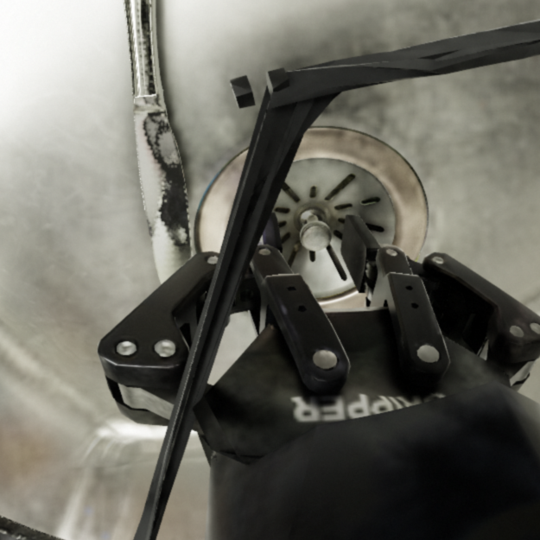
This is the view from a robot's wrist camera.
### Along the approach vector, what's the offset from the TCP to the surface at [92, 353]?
around 6 mm

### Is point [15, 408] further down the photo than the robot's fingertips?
yes

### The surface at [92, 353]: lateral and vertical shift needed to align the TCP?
140 mm to the left; 100 mm down

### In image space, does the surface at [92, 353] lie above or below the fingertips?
below

